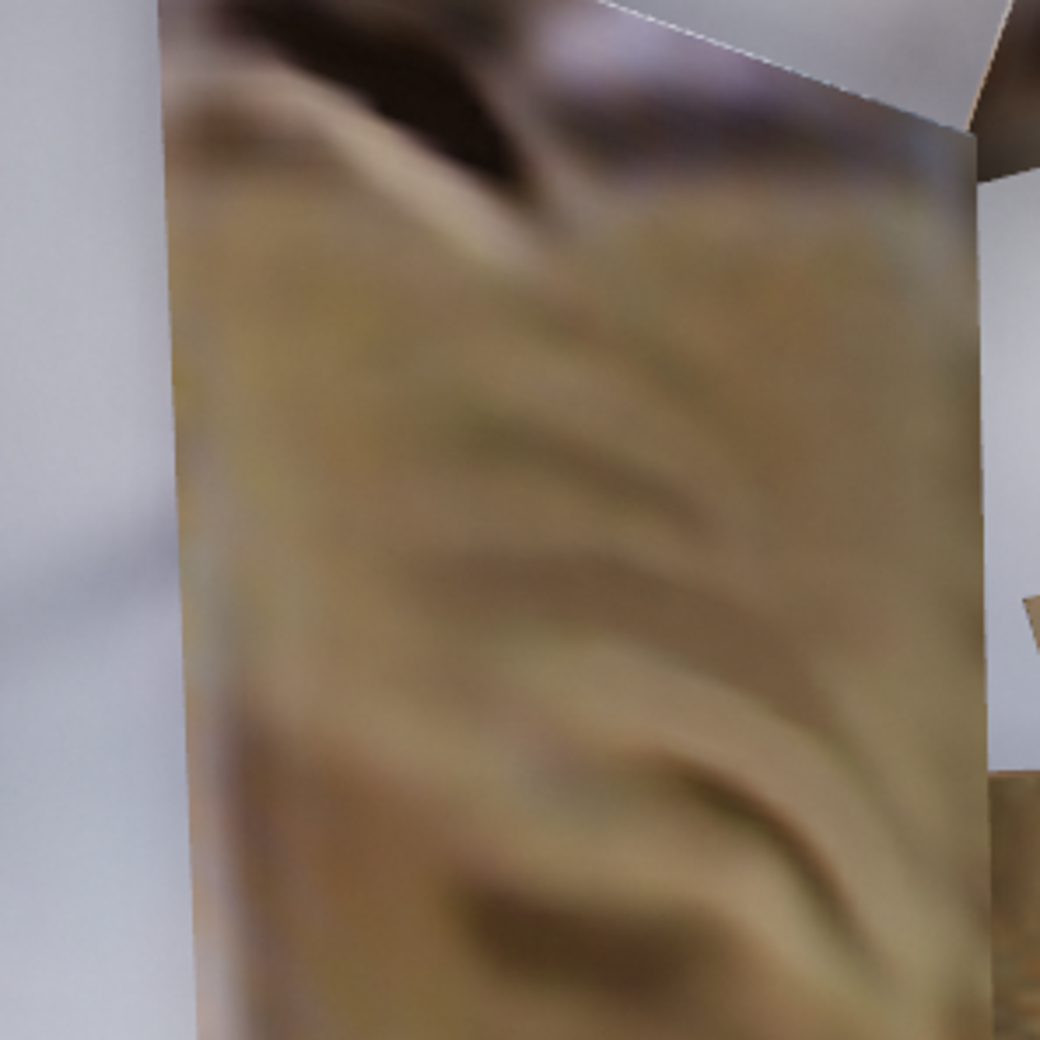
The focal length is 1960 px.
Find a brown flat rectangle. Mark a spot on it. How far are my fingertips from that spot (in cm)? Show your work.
Where the fingertips would meet: pixel (585, 722), depth ≈ 8.4 cm
Brown flat rectangle: pixel (432, 558), depth ≈ 10.0 cm
Ahead = object depth − fingertip depth = 10.0 − 8.4 = 1.6 cm
Right of the fingertips ≈ -0.7 cm
Down from the fingertips ≈ -0.7 cm
Total distance = √(ahead² + right² + down²) = √(1.6² + (-0.7)² + (-0.7)²) = 1.9 cm
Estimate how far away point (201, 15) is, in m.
0.091
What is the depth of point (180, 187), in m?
0.094
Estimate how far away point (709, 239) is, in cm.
9.2
